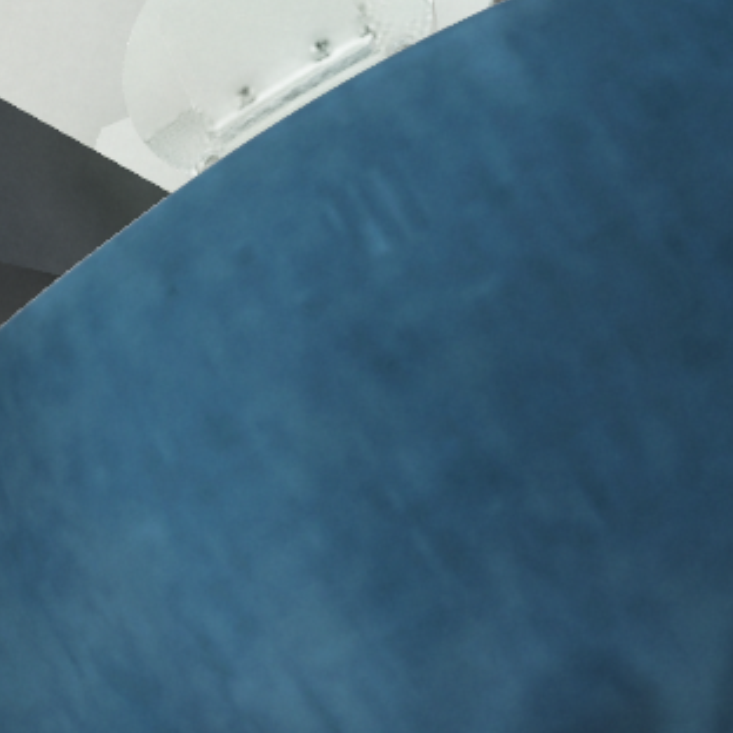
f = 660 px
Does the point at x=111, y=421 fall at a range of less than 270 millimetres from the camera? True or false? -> True
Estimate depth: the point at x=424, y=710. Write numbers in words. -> One hundred nineteen millimetres
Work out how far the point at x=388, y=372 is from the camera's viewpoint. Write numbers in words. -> One hundred twenty-two millimetres
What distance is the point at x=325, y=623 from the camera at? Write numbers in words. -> One hundred twenty-four millimetres
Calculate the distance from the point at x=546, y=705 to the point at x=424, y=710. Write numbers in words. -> Twenty-five millimetres
